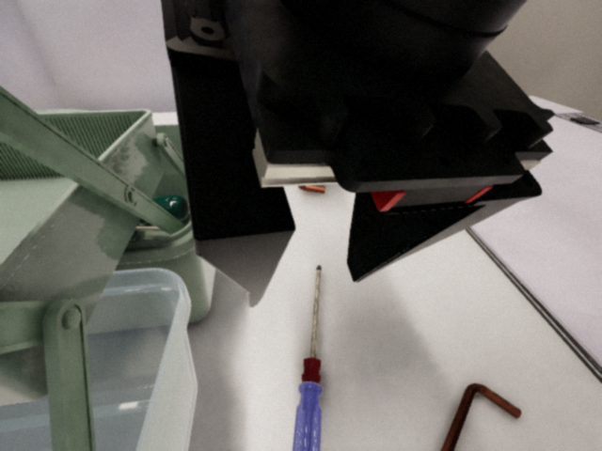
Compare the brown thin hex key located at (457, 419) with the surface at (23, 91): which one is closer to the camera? the brown thin hex key located at (457, 419)
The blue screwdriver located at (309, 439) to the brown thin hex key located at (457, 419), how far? approximately 4.0 in
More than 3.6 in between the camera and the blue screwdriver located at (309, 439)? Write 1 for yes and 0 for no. 1
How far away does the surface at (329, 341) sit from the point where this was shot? approximately 9.2 in
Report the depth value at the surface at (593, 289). approximately 10.5 in
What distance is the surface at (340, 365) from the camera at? approximately 8.6 in
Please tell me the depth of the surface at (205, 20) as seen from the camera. approximately 3.1 in
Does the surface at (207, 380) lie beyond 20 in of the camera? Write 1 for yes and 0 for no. 0
